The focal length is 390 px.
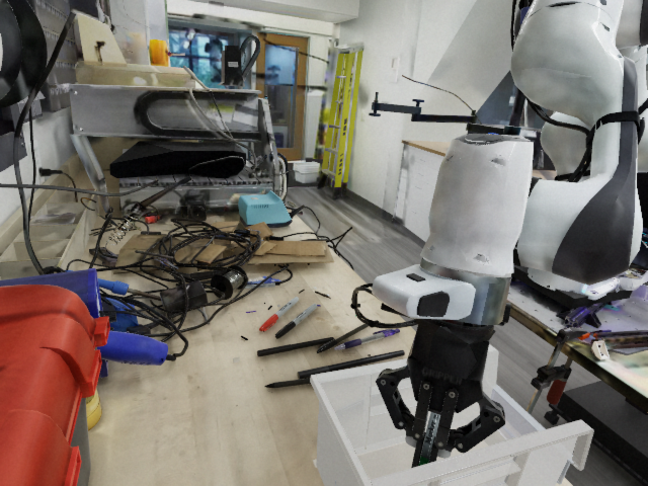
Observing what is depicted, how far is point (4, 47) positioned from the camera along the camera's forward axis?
0.39 metres

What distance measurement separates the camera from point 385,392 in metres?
0.42

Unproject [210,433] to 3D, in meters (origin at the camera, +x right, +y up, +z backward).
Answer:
(-0.144, -0.241, -0.498)

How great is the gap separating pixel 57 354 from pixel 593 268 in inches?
18.43

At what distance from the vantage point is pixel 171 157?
124.0 cm

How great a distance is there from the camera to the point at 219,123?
1.38 m

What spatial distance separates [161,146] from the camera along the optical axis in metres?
1.30

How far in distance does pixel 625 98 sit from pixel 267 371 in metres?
0.57

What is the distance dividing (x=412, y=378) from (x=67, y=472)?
1.002ft

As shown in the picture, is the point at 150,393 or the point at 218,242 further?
the point at 218,242

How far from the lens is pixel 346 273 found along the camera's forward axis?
964 millimetres

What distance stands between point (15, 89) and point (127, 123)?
0.84 metres

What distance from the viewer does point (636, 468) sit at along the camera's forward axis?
1.50 m

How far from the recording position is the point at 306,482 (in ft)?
1.47

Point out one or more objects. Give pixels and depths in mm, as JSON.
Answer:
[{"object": "black power adapter", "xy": [173, 295], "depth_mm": 733}, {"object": "blue tool handle", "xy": [142, 347], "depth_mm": 520}, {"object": "light blue soldering station", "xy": [270, 214], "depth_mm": 1191}]

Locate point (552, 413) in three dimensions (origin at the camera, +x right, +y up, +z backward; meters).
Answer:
(1.042, -0.778, -1.797)

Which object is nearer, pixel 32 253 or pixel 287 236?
pixel 32 253
